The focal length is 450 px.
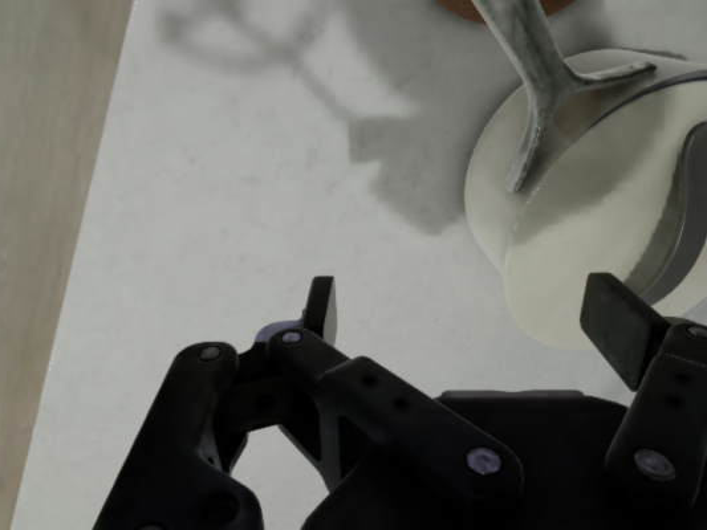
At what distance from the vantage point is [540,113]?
9.75 inches

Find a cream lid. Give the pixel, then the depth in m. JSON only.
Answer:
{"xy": [659, 174], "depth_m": 0.269}

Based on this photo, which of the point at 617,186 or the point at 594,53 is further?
the point at 594,53

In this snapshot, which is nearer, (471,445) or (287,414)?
(471,445)

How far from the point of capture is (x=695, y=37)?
0.35 metres

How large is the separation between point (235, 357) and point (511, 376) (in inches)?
19.54

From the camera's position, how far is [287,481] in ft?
1.86

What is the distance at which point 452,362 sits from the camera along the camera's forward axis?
0.50m

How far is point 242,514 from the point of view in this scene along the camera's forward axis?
67 millimetres

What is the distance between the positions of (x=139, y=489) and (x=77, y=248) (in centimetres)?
33.4

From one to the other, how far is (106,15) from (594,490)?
4.260 feet

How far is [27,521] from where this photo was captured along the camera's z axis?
0.52 metres

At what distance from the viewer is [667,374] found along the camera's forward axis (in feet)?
0.28

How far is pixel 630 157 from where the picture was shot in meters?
0.26

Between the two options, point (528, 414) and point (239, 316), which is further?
point (239, 316)

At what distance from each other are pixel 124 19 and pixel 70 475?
1.00 metres

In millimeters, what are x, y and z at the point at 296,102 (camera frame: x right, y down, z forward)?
(-40, -115, 320)

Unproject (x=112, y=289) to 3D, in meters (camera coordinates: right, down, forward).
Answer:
(-0.197, 0.020, 0.375)
